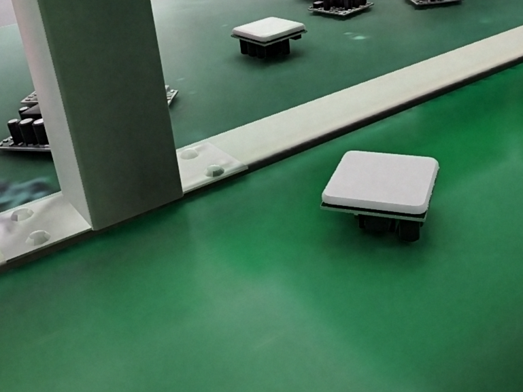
For a two-finger grasp, how wide is the white slab seen at (405, 179)? Tell me briefly.
Just about 37 millimetres.

What's the depth to the white slab seen at (405, 179)? Answer in a sentence.
It's roughly 223 millimetres from the lens.

